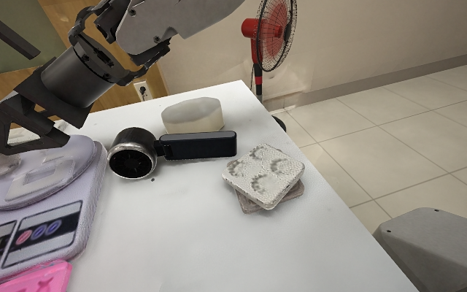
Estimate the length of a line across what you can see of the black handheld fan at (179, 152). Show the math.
Actual span ≈ 16.8 cm
Edges: (107, 152), (237, 152)
Span in pixels = 237 - 107 = 130 px
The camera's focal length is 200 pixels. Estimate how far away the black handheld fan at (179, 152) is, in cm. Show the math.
Depth = focal length × actual span / span in pixels = 200 × 16.8 / 130 = 25.8 cm
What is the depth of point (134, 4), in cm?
19.0
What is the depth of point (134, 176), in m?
0.276
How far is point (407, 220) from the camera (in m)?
0.598
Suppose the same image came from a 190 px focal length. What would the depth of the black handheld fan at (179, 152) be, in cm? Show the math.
Depth = focal length × actual span / span in pixels = 190 × 16.8 / 130 = 24.6 cm
